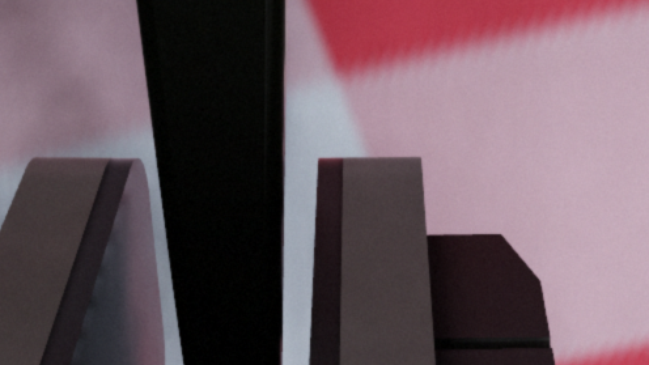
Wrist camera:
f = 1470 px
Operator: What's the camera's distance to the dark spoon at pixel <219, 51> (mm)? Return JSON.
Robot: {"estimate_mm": 86}
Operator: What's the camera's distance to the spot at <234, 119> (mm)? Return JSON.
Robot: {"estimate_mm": 88}
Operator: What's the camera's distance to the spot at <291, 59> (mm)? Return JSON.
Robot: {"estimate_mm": 146}
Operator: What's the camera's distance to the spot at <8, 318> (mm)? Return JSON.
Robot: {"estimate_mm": 81}
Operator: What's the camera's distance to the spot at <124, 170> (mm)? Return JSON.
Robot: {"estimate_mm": 94}
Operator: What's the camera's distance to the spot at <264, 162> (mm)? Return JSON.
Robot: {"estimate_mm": 90}
